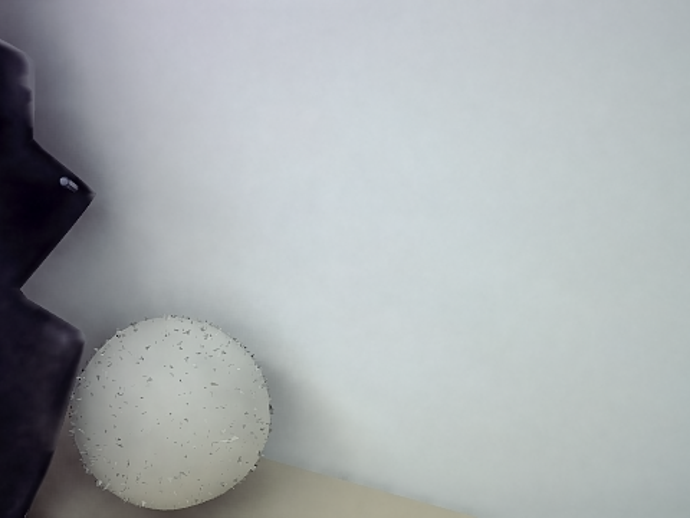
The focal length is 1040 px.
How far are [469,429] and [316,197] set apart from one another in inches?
2.26

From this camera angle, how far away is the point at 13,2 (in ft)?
0.730

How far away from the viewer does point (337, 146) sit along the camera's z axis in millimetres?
205

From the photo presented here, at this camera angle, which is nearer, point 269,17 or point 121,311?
point 269,17

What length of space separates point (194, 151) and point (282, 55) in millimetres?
30

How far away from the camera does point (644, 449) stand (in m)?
0.202

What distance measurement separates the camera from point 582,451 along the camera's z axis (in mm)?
207

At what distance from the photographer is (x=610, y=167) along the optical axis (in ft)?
0.609

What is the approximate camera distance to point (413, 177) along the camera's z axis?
201 mm

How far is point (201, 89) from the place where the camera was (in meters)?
0.212

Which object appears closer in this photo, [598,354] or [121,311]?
[598,354]

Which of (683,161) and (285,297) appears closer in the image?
(683,161)

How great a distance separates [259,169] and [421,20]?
0.047 m

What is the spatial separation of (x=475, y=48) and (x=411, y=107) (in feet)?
0.055

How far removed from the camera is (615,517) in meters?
0.210

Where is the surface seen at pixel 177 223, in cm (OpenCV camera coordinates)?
(-3.6, -0.8, 22.6)

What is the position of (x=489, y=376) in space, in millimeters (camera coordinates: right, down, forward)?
(29, 24, 210)
